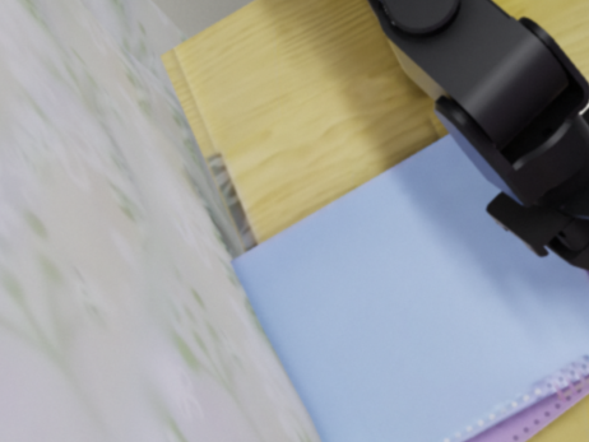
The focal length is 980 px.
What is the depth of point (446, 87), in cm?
55.6
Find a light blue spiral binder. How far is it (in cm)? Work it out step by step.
Location: (469, 338)
Edge pixels: (354, 189), (492, 426)
Span in pixels = √((492 − 354)² + (426 − 189)²) = 274 px
Real span ≈ 21.1 cm
Depth = focal length × real span ÷ span in pixels = 980 × 21.1 ÷ 274 = 75.5 cm
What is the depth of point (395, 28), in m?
0.572
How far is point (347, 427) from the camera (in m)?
0.738
